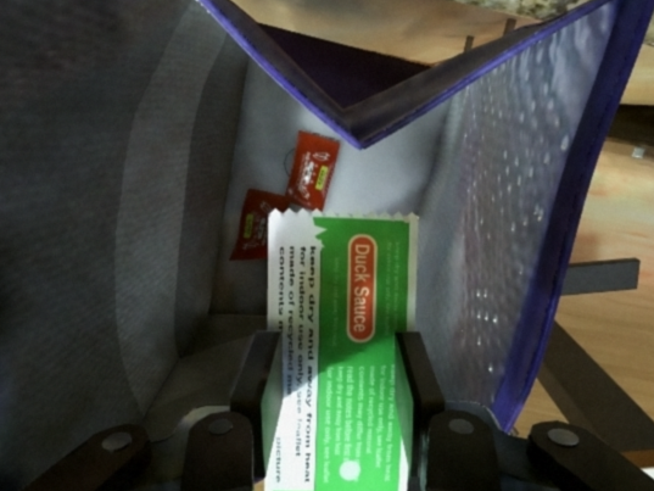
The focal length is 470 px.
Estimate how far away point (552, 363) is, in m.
0.79
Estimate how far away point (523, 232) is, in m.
0.18
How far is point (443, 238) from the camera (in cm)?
34.4
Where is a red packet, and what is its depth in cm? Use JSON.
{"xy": [320, 155], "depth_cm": 49.1}
